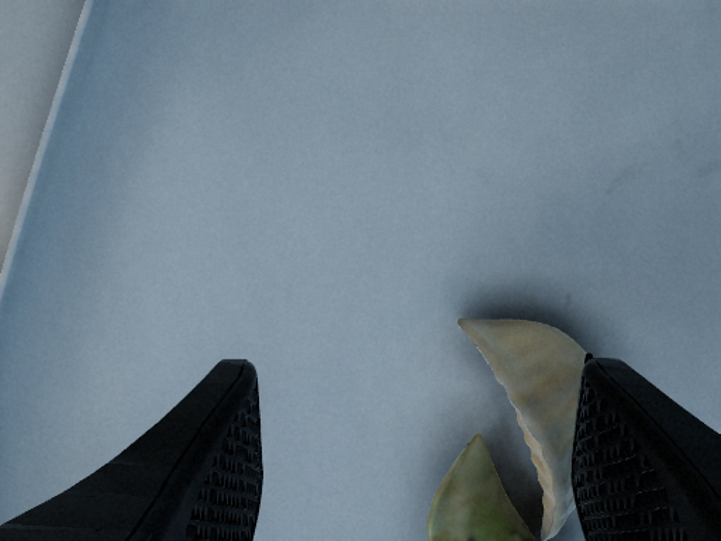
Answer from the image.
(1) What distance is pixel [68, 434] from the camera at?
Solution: 186 mm
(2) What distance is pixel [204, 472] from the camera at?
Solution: 90 mm
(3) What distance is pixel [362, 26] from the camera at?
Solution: 178 mm
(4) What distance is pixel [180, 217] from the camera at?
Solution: 183 mm
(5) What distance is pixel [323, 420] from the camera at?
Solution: 189 mm
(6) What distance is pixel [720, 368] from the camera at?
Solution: 188 mm
